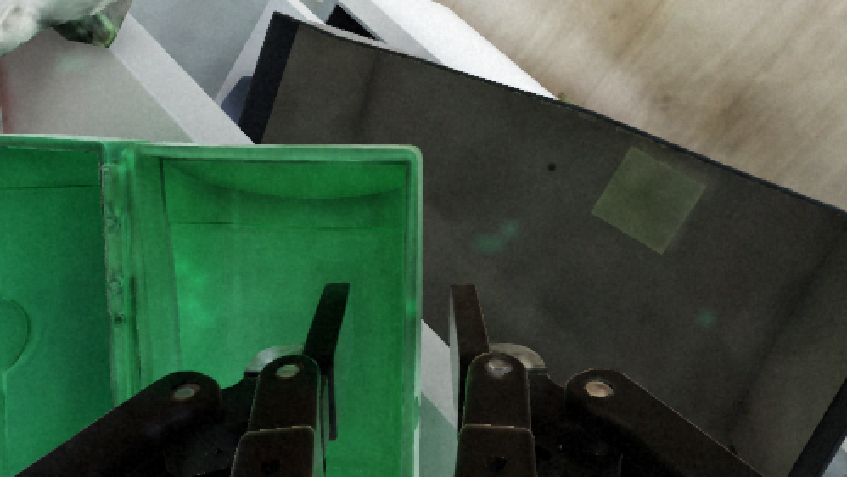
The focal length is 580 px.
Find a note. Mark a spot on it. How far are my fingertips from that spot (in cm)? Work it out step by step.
Where the fingertips would meet: pixel (401, 314), depth: about 16.0 cm
Note: pixel (661, 197), depth: about 33.6 cm
Forward = object depth - fingertip depth = 33.6 - 16.0 = 17.6 cm
Right of the fingertips: about 14.4 cm
Down from the fingertips: about -2.5 cm
Straight-line distance = sqrt(forward^2 + right^2 + down^2) = sqrt(17.6^2 + 14.4^2 + (-2.5)^2) = 22.9 cm
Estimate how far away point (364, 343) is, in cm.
18.8
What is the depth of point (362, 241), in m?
0.18
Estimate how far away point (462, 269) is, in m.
0.39
